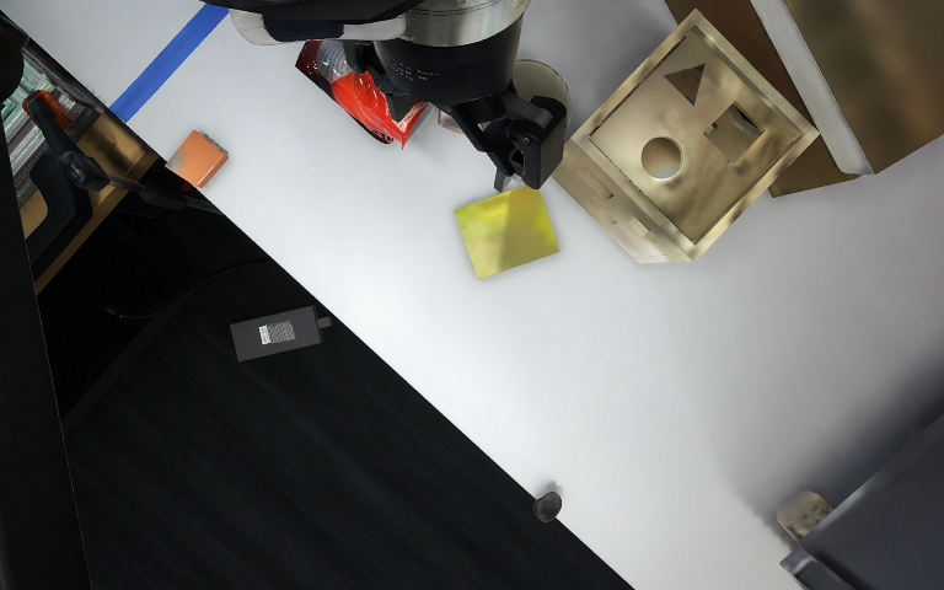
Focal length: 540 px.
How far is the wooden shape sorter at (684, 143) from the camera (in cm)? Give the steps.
True span ≈ 11.9 cm
Edge pixels: (639, 189), (745, 83)
Span in the image = sqrt((745 - 639)^2 + (189 - 83)^2) = 150 px
Distance from the camera = focal length * true span / span in the image = 540 * 11.9 / 150 = 42.8 cm
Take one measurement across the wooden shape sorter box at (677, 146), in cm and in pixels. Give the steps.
True span ≈ 14.0 cm
Edge pixels: (618, 88), (743, 211)
Span in the image = sqrt((743 - 618)^2 + (211 - 88)^2) = 175 px
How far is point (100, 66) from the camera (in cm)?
55.7
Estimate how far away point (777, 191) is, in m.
0.556
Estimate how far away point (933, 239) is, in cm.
57.5
